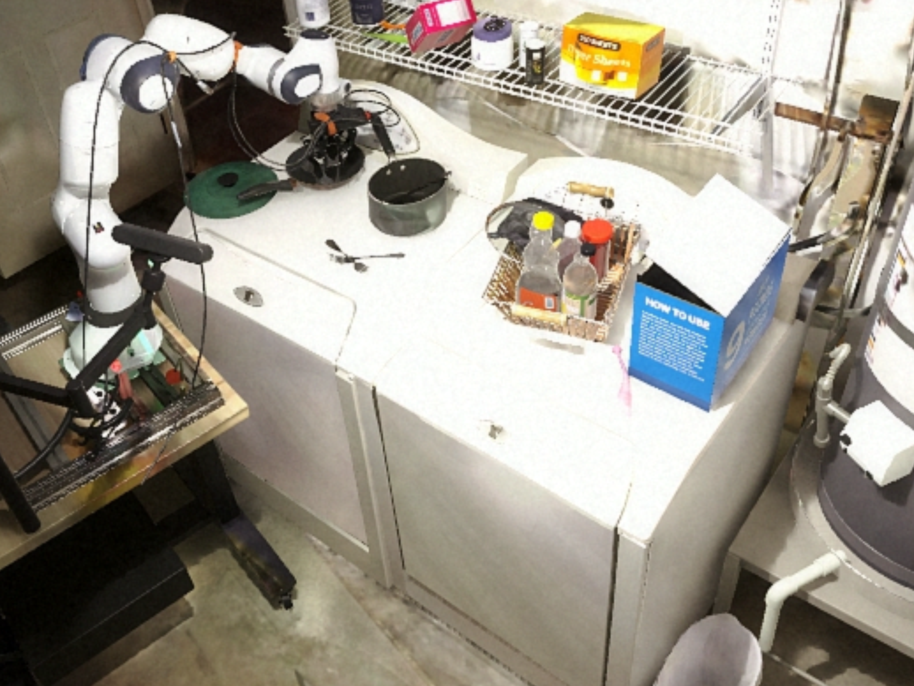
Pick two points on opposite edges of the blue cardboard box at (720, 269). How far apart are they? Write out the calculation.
Real span: about 38.5 cm
Edge pixels: (642, 381), (764, 208)
Apparent span = sqrt((764 - 642)^2 + (381 - 208)^2) = 212 px
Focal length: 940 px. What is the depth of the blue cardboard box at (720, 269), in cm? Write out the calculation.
Distance = focal length * real span / apparent span = 940 * 38.5 / 212 = 170.7 cm
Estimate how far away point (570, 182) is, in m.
2.051
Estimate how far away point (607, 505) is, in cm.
164.0
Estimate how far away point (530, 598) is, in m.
1.991
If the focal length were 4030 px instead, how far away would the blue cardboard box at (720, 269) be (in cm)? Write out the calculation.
Distance = focal length * real span / apparent span = 4030 * 38.5 / 212 = 731.9 cm
